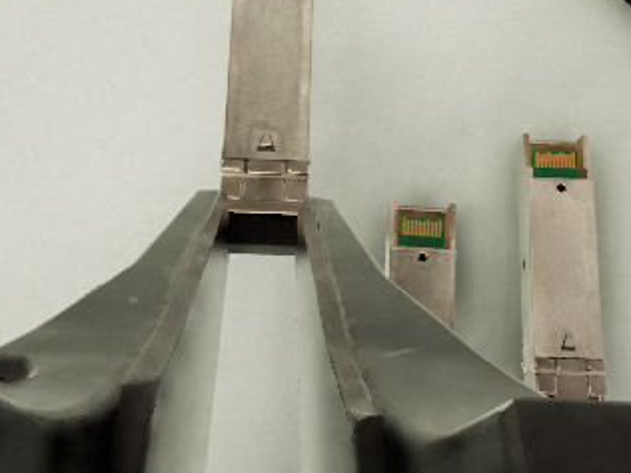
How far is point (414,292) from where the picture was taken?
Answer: Along the camera's viewing axis, point (414,292) is 7.6 in out.
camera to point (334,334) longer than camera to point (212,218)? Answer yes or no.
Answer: no
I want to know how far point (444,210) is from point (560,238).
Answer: The actual distance between point (444,210) and point (560,238) is close to 0.9 in.
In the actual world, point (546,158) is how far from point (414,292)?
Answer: Taking depth into account, point (546,158) and point (414,292) are 1.6 in apart.
